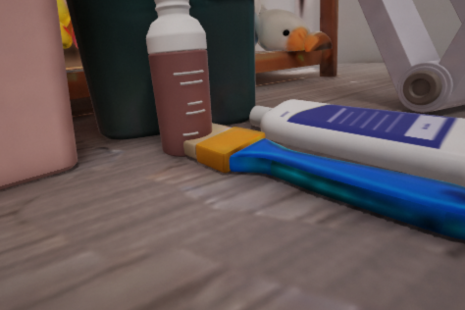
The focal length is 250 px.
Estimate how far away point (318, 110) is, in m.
0.180
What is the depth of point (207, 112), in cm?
17.2
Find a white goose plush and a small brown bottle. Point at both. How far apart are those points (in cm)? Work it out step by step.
White goose plush: at (275, 35), depth: about 45.7 cm
Small brown bottle: at (175, 114), depth: about 16.4 cm
Offset in the image plane: about 22.9 cm
Depth offset = 45.7 - 16.4 = 29.3 cm
Straight-line distance = sqrt(offset in the image plane^2 + depth offset^2) = sqrt(22.9^2 + 29.3^2) = 37.2 cm
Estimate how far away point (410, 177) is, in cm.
10.5
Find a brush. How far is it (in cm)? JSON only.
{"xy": [243, 149], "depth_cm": 14.8}
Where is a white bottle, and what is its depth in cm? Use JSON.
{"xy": [354, 130], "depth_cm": 14.8}
